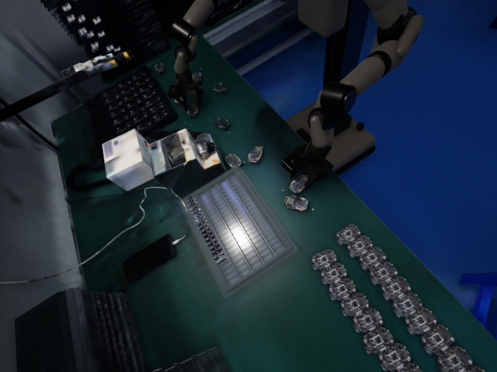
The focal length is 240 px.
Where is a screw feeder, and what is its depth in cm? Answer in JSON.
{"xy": [189, 165], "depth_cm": 69.3}
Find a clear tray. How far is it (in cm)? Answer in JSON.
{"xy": [229, 196], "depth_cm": 71.7}
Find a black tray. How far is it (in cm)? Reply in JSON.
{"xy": [102, 128], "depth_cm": 100.4}
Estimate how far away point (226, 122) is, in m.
0.883
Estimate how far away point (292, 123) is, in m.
1.538
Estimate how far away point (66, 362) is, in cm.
44.3
